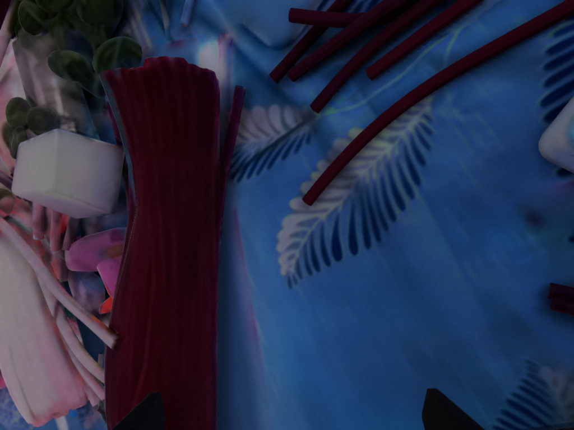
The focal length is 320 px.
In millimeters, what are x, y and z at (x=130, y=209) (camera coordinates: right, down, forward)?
(-113, -4, 231)

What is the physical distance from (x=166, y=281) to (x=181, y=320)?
25 millimetres

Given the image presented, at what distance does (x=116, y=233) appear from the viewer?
249mm

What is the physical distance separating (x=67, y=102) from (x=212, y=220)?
0.18 metres

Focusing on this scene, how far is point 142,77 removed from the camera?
188mm

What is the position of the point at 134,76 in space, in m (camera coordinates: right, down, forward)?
(-0.090, -0.082, 0.190)

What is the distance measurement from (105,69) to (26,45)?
0.09 m

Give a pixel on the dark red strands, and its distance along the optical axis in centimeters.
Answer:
[312, 18], 18.5 centimeters

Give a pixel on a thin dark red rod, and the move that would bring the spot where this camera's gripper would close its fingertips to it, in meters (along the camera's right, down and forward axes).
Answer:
(333, 169), offset (0.025, -0.091, 0.080)

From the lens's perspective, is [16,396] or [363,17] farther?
[16,396]

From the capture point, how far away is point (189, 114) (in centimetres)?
19.1

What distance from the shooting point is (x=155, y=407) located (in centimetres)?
10.4

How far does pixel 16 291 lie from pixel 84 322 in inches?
3.89

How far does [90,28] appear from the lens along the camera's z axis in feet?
0.81

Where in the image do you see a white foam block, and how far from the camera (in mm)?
(54, 166), 197 mm

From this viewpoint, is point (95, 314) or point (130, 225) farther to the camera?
point (95, 314)

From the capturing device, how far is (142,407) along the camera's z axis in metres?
0.10

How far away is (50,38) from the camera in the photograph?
10.86 inches

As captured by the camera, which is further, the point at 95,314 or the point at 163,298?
the point at 95,314

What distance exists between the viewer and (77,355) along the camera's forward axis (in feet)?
0.81
